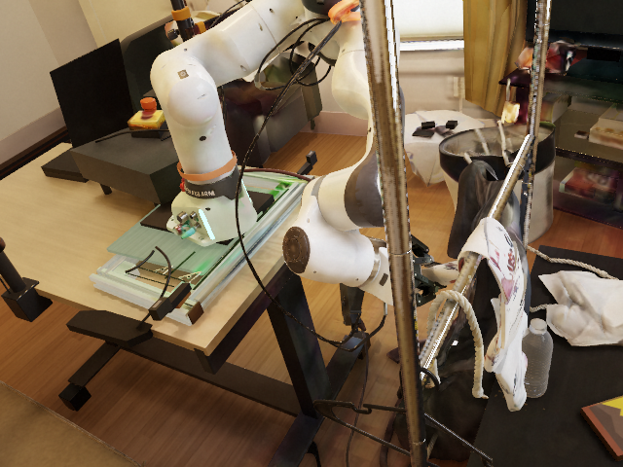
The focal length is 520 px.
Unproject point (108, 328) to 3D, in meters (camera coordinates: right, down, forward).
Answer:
(-0.420, 0.196, 1.073)

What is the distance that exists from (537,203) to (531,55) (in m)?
0.584

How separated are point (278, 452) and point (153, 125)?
97.2 centimetres

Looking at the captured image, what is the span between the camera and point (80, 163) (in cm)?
147.5

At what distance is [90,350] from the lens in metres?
2.082

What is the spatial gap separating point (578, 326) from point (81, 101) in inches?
56.76

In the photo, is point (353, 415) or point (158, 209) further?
point (353, 415)

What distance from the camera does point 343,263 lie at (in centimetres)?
79.0

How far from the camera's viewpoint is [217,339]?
1014mm

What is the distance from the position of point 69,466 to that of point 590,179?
2118 mm

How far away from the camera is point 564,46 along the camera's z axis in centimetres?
197.9

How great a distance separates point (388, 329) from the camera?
6.219 ft

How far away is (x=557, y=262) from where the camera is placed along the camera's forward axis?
1.374 meters

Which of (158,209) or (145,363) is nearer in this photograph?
(158,209)

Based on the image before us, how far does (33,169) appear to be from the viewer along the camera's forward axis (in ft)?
5.928

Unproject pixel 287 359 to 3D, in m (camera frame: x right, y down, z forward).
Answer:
(-0.064, 0.339, 1.399)

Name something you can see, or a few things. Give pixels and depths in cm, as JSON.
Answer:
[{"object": "patterned cloth", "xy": [513, 362], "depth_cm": 94.9}, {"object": "chrome clothes rack", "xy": [380, 53], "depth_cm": 40.6}, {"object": "white cloth", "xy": [608, 302], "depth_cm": 118.2}, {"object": "black hanger", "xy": [328, 404], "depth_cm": 87.5}, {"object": "white rope", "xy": [466, 306], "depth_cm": 76.1}]

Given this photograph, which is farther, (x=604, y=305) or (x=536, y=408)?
(x=604, y=305)
